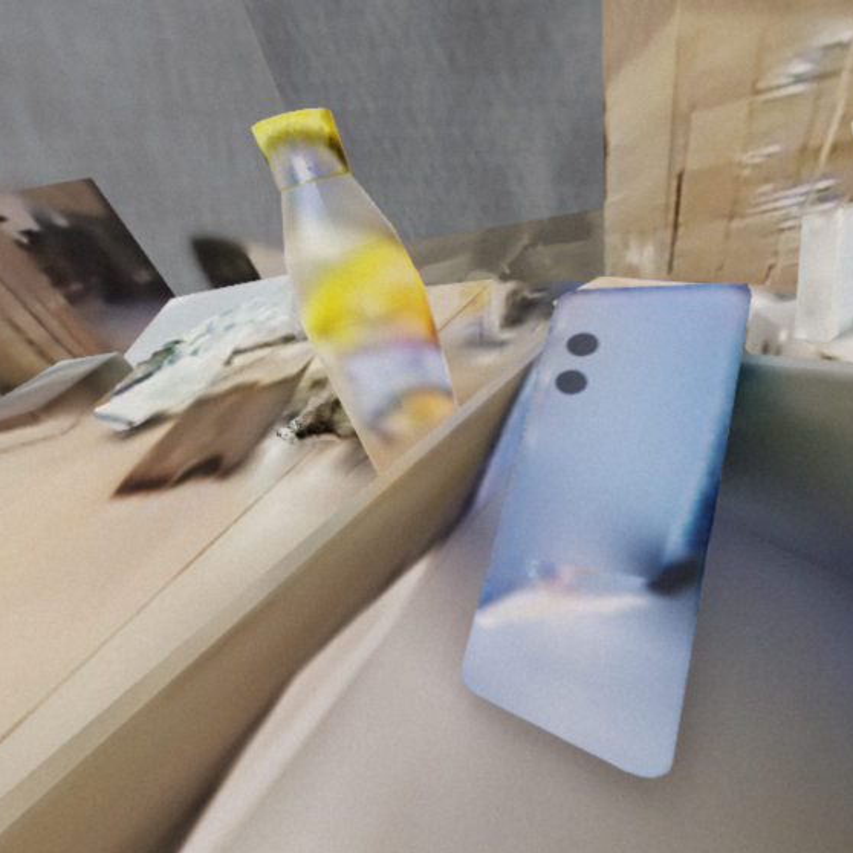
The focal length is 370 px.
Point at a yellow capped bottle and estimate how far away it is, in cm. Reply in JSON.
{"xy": [370, 300], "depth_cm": 15.9}
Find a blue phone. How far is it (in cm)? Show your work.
Position in the image: (607, 567)
Edge pixels: (563, 739), (639, 286)
Span in the image = sqrt((639 - 563)**2 + (739 - 286)**2) = 459 px
Real span ~ 16.2 cm
Distance = focal length * real span / span in the image = 370 * 16.2 / 459 = 13.1 cm
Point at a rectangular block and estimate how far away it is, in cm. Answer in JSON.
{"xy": [3, 421], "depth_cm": 43.0}
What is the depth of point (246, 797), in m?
0.116
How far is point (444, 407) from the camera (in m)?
0.205
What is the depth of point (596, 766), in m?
0.114
